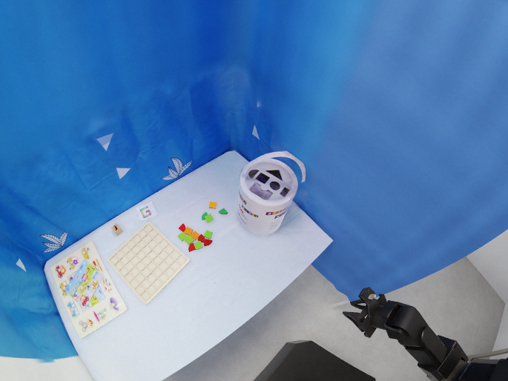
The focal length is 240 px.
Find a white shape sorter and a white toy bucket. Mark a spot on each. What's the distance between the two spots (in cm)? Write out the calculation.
White shape sorter: at (268, 162), depth: about 76.9 cm
White toy bucket: at (265, 216), depth: about 71.6 cm
Gap across the image: about 16.8 cm
Depth gap = 76.9 - 71.6 = 5.3 cm
Straight-line distance = sqrt(gap across the image^2 + depth gap^2) = sqrt(16.8^2 + 5.3^2) = 17.6 cm
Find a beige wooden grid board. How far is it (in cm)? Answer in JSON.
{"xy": [143, 275], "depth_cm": 67.6}
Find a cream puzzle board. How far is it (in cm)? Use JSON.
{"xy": [91, 282], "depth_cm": 62.0}
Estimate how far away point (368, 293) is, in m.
0.43
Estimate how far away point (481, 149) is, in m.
0.32
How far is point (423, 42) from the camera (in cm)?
32.9
